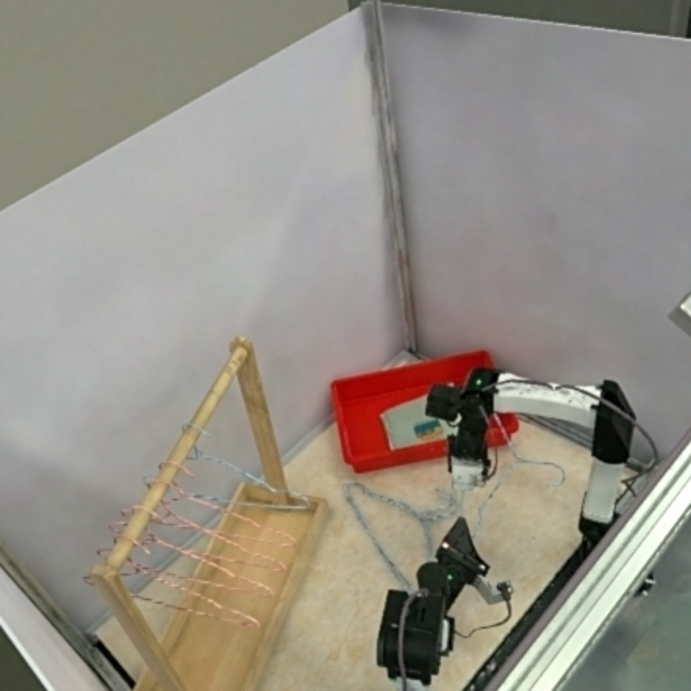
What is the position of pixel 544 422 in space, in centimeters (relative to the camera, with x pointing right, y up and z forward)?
(51.4, -20.2, 194.2)

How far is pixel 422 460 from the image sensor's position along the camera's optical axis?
6.163 feet

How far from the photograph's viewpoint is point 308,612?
1623 millimetres

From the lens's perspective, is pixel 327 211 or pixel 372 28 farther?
pixel 327 211

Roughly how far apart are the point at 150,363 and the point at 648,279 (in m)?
1.026

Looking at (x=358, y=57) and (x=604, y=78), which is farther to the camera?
(x=358, y=57)

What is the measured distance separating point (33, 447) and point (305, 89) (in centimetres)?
91.2

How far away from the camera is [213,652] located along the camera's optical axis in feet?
5.166

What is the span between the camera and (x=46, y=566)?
151.2cm

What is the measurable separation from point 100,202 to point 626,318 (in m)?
1.103

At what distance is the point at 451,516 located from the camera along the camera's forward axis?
1.756 meters

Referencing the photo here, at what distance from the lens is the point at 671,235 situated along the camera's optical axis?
1.430 m

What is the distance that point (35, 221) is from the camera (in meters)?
1.217

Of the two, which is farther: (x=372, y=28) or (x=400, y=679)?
(x=372, y=28)

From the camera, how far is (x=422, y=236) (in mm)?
1938

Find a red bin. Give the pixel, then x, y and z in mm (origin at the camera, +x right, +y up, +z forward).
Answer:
[366,426], at (56, -219, 2004)

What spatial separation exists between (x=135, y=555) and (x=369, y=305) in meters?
0.889

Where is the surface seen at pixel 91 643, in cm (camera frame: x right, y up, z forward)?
(-60.7, -71.1, 170.3)
